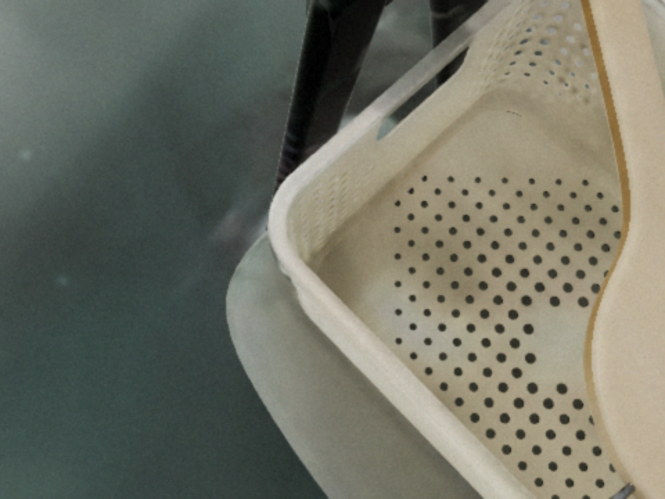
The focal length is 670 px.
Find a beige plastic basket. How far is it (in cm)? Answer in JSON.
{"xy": [420, 144], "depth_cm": 46.5}
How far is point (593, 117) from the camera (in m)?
0.467
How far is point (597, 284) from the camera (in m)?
0.470
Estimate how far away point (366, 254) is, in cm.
47.1
